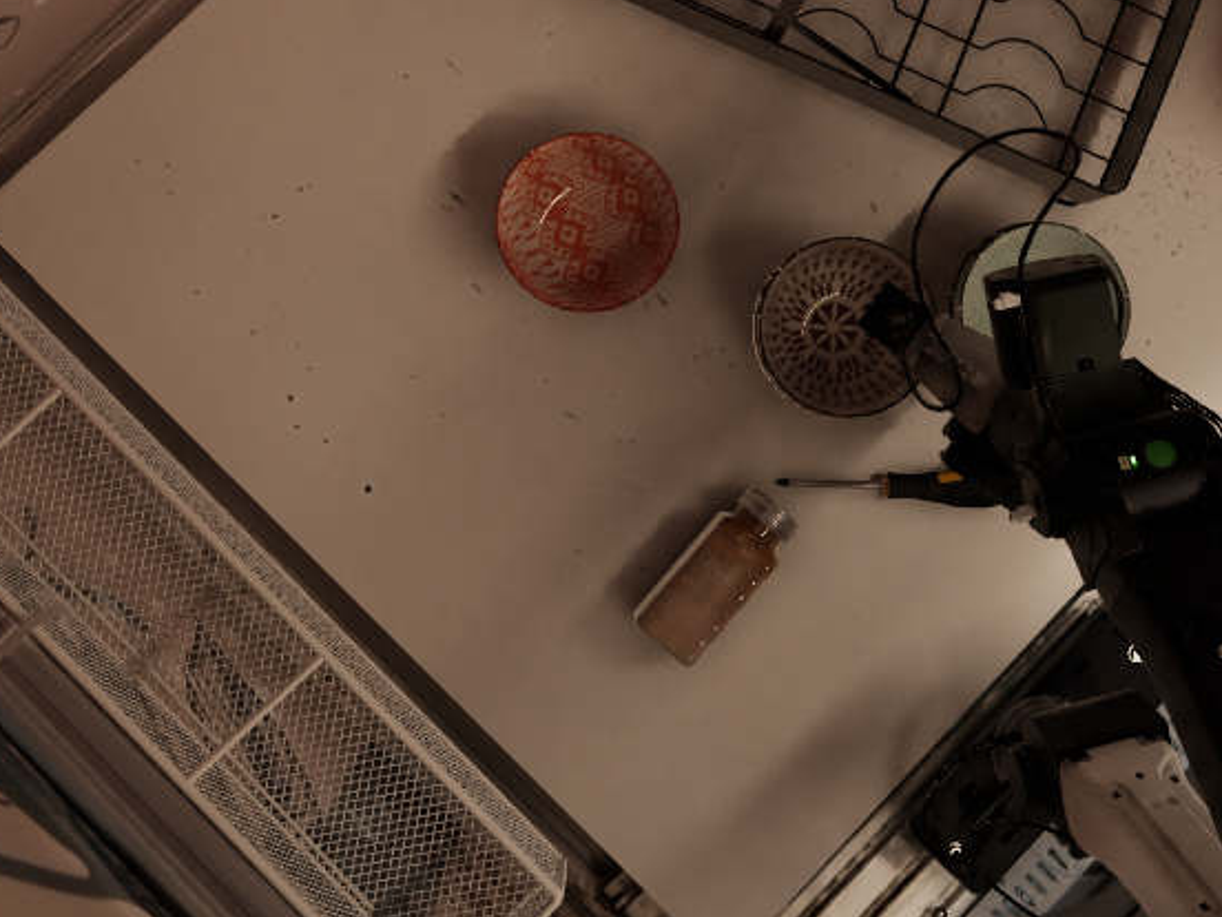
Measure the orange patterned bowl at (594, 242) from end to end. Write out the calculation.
True size ≈ 11.8 cm
Edges: (493, 222), (679, 222)
Size in the image = 679 − 493 = 186 px
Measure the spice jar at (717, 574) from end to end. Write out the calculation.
True size ≈ 10.1 cm
Edges: (658, 644), (762, 522)
Size in the image = √((762 − 658)² + (644 − 522)²) = 160 px
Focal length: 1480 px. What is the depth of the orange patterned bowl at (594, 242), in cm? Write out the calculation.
Distance from the camera = focal length × true size ÷ size in the image = 1480 × 11.8 ÷ 186 = 93.9 cm
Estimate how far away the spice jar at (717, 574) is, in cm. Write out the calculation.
Distance from the camera = focal length × true size ÷ size in the image = 1480 × 10.1 ÷ 160 = 93.4 cm
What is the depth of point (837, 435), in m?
1.004
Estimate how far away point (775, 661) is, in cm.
99.0
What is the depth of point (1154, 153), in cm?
103.7
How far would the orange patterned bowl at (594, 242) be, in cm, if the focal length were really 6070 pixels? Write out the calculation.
Distance from the camera = focal length × true size ÷ size in the image = 6070 × 11.8 ÷ 186 = 385.1 cm
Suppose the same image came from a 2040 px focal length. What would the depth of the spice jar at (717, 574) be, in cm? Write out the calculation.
Distance from the camera = focal length × true size ÷ size in the image = 2040 × 10.1 ÷ 160 = 128.8 cm
